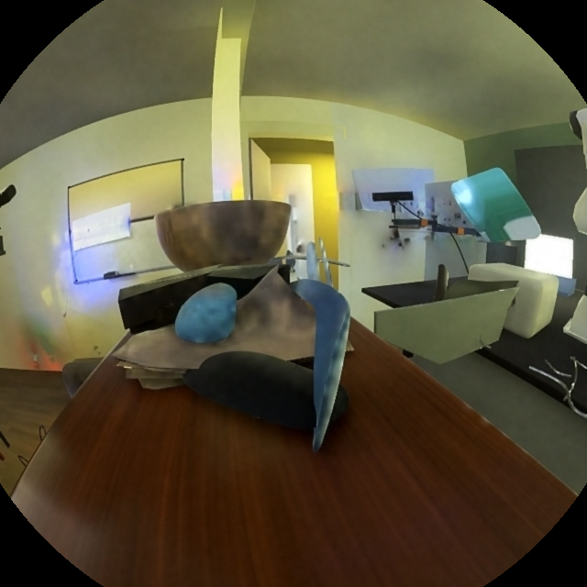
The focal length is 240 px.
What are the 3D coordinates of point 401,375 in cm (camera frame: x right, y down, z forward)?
(6.9, 5.3, 13.8)

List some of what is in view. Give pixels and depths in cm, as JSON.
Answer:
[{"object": "blue curved utensil", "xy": [328, 353], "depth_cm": 10.8}, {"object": "flat paper bag", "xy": [280, 323], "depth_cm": 19.4}]

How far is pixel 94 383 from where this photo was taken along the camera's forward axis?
0.125 meters

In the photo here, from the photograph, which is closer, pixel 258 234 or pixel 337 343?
pixel 337 343

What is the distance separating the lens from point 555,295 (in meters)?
0.380

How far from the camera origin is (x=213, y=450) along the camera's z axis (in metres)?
0.088

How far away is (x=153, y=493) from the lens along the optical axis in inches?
2.38

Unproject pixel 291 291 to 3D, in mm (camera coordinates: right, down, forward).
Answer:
(-2, -2, 213)

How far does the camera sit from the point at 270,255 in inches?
16.62

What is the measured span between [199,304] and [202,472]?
0.129 meters

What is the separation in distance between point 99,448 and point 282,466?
93 millimetres

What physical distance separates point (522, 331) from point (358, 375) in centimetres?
55.9

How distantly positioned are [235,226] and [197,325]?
0.689 ft

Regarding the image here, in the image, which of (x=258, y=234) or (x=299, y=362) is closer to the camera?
(x=299, y=362)

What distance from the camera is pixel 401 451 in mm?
82

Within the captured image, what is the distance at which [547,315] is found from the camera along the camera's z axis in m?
0.381

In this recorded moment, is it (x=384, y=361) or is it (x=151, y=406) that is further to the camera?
(x=384, y=361)

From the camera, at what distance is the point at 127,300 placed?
0.183 metres
